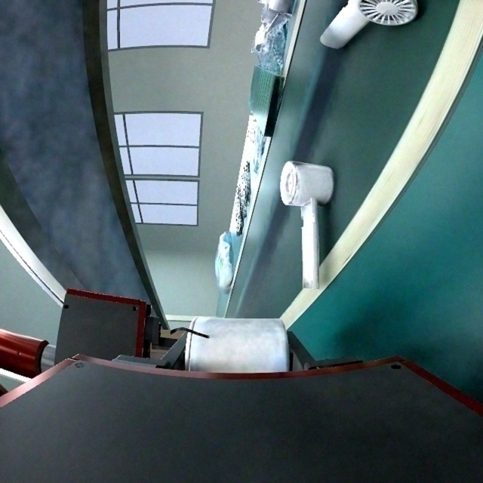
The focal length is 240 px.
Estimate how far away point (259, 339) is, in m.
0.13
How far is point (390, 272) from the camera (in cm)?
18.2
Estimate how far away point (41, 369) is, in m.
0.15
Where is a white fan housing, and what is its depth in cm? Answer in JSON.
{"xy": [345, 27], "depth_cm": 17.9}
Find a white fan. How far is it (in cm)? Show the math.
Location: (318, 177)
Endpoints: (305, 288), (314, 164)
Span in pixels = sqrt((314 - 305)**2 + (288 - 164)**2) = 124 px
Real span ~ 15.7 cm
Distance from the camera = focal length * real span / span in pixels = 240 * 15.7 / 124 = 30.4 cm
